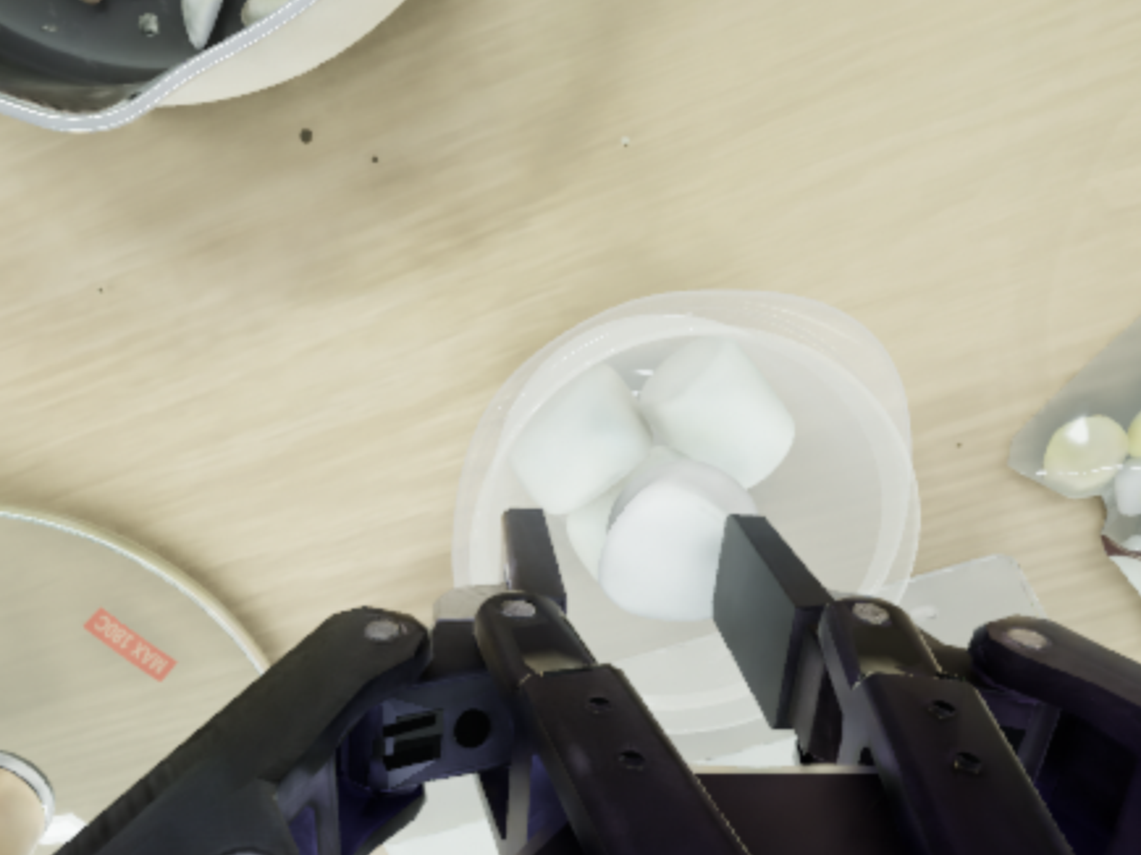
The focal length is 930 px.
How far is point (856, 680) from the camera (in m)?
0.110
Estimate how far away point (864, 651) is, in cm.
11.6
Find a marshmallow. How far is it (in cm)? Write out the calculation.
Position in the image: (748, 426)
Opposite edges: (671, 355), (766, 474)
Apparent size = sqrt((766 - 671)^2 + (474 - 355)^2) = 152 px
Physical size: about 3.7 cm
Distance from the camera = focal length * physical size / apparent size = 930 * 3.7 / 152 = 22.6 cm
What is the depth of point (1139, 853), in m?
0.107
